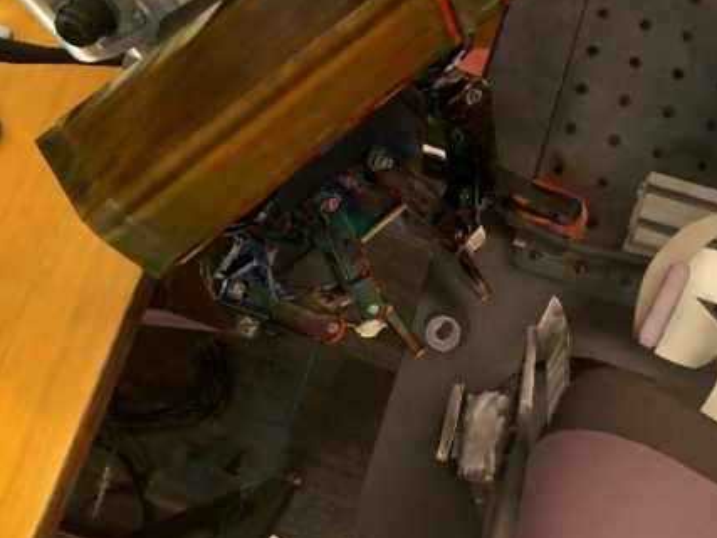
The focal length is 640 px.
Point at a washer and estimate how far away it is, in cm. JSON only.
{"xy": [440, 343], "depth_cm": 34.3}
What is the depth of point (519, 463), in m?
0.196
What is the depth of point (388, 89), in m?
0.142
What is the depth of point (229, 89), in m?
0.125
